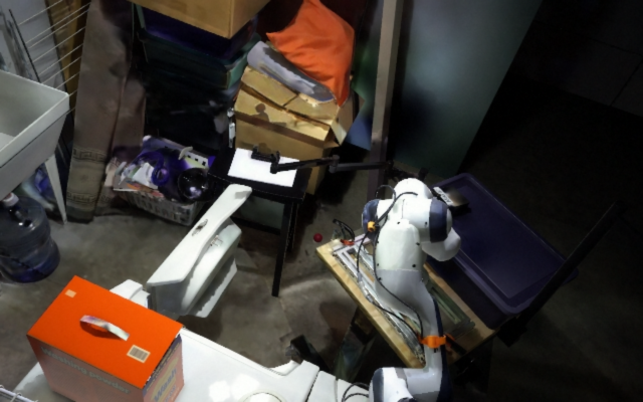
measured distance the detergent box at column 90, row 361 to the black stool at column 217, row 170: 4.3 feet
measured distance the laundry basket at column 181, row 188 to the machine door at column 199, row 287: 3.3 feet
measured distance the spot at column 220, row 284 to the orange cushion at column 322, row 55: 3.8 feet
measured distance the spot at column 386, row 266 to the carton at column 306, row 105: 4.7 feet
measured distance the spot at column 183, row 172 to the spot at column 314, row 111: 2.7 feet
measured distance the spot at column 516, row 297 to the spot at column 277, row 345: 4.1 feet
